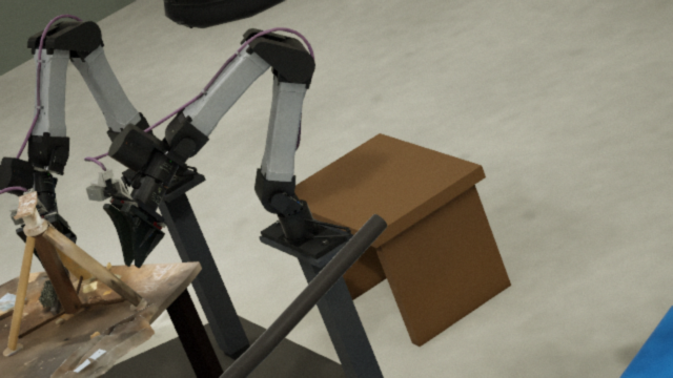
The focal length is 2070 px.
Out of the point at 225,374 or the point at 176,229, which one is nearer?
the point at 225,374

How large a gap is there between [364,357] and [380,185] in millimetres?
528

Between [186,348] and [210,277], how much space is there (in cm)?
45.0

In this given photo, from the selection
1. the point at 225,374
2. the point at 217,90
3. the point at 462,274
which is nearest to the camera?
the point at 225,374

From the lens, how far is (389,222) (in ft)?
14.14

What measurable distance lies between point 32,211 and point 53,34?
20.47 inches

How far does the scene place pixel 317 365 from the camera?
14.801 ft

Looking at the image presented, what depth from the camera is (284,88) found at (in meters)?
3.83

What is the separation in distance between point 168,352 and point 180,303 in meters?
0.73

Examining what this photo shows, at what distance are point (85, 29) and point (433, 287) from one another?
914mm

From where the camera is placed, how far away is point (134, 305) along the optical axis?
400.2 cm

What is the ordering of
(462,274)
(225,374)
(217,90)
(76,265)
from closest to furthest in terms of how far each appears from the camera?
(225,374)
(217,90)
(76,265)
(462,274)

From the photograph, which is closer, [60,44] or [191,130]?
[191,130]

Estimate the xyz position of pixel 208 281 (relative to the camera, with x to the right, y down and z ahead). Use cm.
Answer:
(-28.3, 20.6, 458.4)

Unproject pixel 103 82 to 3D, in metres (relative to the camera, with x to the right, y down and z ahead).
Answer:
(-0.488, -0.224, 4.346)

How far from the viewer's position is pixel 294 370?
4529mm

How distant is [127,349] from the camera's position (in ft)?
12.65

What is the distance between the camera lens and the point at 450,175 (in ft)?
14.45

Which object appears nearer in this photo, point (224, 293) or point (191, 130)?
point (191, 130)

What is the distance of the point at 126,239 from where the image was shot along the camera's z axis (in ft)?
12.63

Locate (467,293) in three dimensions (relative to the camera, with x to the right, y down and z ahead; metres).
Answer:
(0.282, 0.226, 4.468)

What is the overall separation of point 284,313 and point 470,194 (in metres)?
1.86

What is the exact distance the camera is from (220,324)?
462.1cm
